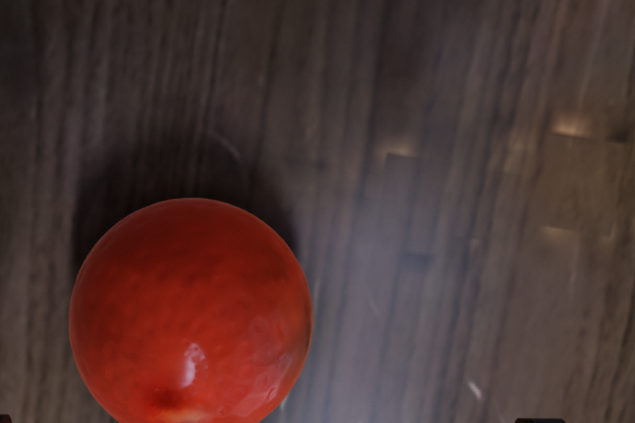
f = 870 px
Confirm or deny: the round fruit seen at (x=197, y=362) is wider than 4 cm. Yes.
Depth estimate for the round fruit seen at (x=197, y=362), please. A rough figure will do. About 18 cm from the camera.
